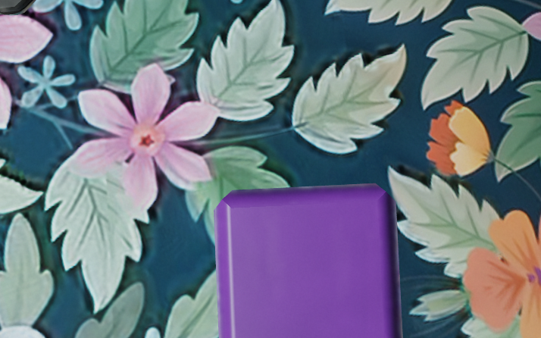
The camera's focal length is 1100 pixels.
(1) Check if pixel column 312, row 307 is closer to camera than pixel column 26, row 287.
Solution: yes
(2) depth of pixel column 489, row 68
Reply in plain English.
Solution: Depth: 59.0cm.
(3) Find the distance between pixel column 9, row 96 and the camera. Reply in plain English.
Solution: 55.6cm.
